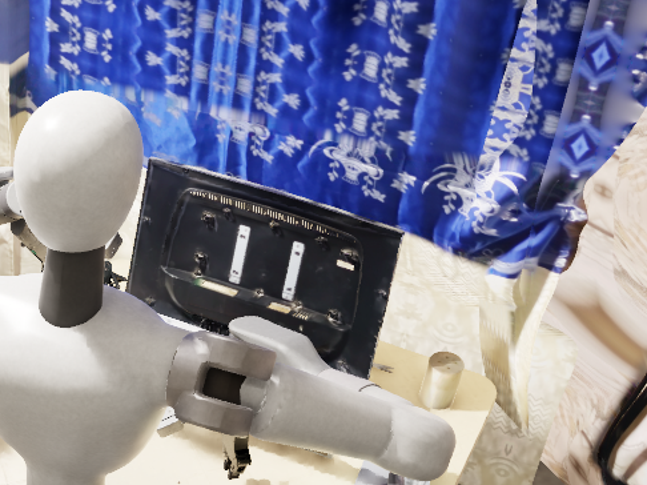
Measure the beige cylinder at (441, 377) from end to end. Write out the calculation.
Real span ≈ 10.8 cm
Edge pixels: (432, 408), (450, 351)
Apparent span = √((450 − 432)² + (408 − 351)²) = 60 px
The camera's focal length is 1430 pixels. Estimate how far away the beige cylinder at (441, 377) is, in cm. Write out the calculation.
Distance = focal length × real span ÷ apparent span = 1430 × 10.8 ÷ 60 = 257.4 cm
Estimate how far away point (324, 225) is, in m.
2.496
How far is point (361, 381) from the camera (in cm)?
201.3
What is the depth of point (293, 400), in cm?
180.7
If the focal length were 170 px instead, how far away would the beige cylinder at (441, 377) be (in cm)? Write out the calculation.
Distance = focal length × real span ÷ apparent span = 170 × 10.8 ÷ 60 = 30.6 cm
